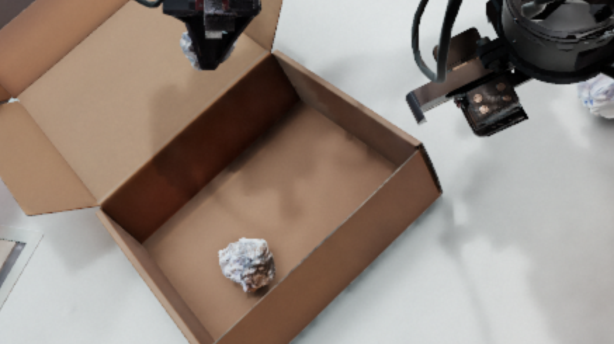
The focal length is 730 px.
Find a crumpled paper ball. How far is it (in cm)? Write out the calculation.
Position in the image: (247, 266)
Opposite edges: (224, 276), (271, 253)
Size in the image = sqrt((271 - 224)^2 + (276 - 253)^2) = 52 px
True size: about 3.9 cm
Distance = focal length * true size / size in the image = 730 * 3.9 / 52 = 54.8 cm
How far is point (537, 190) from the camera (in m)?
0.509
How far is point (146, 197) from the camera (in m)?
0.617
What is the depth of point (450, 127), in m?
0.574
